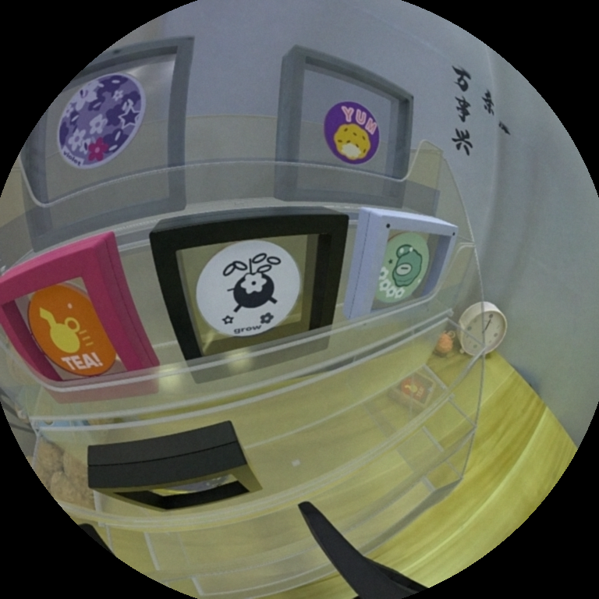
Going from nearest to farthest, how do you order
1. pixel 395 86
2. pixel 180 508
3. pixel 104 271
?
pixel 104 271, pixel 180 508, pixel 395 86

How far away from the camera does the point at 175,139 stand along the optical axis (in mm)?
73

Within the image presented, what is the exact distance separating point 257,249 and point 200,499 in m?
0.13

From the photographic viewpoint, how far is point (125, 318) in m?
0.06

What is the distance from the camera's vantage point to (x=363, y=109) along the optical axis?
106mm

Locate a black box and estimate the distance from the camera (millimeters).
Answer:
(210, 454), 57 millimeters

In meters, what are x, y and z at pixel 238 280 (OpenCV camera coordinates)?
(-0.022, -0.007, 0.076)

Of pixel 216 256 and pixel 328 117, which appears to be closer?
pixel 216 256

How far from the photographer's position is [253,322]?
0.292 ft

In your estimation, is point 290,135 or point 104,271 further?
point 290,135

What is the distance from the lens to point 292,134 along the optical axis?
96 millimetres

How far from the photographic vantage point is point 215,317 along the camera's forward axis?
80mm

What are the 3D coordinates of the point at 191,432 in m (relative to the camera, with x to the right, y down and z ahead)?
(-0.039, 0.049, 0.063)

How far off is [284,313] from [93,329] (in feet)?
0.27

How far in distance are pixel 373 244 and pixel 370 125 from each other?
3.93 inches

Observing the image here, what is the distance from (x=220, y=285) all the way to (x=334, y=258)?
0.143 ft

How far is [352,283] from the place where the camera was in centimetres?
12.1

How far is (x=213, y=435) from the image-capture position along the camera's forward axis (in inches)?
2.49
